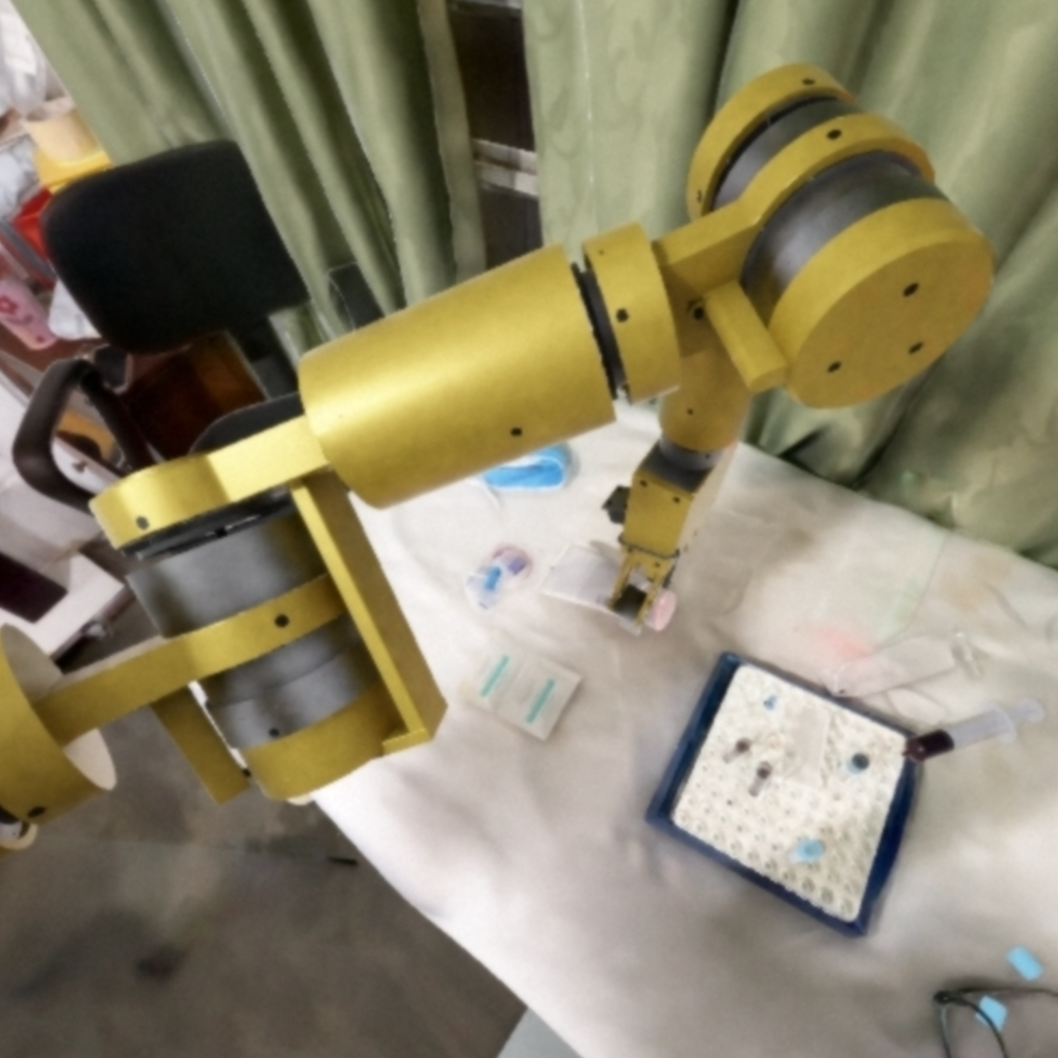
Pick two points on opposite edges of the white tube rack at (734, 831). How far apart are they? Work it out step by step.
True size ≈ 16.7 cm
Opposite edges: (760, 874), (835, 705)
Size in pixels = √((835 - 760)² + (874 - 705)²) = 185 px
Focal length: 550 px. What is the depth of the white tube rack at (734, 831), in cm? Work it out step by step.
Distance = focal length · true size / size in pixels = 550 · 16.7 / 185 = 49.6 cm
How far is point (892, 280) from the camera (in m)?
0.156
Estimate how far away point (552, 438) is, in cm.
21.0
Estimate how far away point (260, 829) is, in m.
1.188
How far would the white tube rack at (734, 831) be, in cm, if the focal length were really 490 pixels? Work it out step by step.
Distance = focal length · true size / size in pixels = 490 · 16.7 / 185 = 44.2 cm
